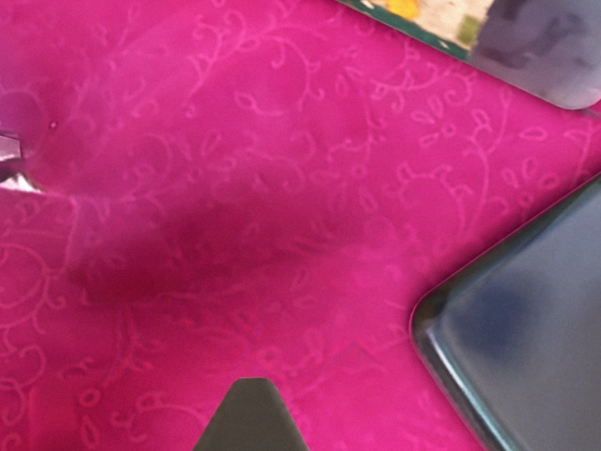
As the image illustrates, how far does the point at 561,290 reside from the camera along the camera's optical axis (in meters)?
0.23

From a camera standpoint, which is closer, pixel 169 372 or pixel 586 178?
pixel 169 372

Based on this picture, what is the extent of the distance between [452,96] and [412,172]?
2.6 cm

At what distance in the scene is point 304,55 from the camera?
0.857 ft

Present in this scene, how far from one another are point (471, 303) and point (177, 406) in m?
0.07

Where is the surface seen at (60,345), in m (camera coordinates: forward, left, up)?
(0.227, 0.056, -0.028)

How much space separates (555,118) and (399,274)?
0.06 m

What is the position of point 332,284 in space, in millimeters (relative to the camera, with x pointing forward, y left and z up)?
(238, -8, -15)

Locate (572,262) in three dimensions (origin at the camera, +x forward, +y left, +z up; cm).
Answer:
(23.7, -6.6, -0.9)

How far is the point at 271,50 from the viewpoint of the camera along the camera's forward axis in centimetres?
26.1

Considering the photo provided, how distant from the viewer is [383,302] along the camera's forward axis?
9.38 inches

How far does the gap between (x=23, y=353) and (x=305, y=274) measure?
0.228ft

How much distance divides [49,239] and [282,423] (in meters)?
0.15

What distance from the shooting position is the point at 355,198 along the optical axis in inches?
9.74

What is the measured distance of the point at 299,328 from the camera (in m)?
0.23

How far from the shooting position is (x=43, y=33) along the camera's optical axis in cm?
25.6

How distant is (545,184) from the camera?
25.5 cm

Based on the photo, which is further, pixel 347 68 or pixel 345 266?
pixel 347 68

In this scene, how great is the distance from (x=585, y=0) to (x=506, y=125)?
1.86 inches

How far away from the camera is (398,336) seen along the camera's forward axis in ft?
0.77

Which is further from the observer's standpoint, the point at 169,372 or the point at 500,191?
the point at 500,191
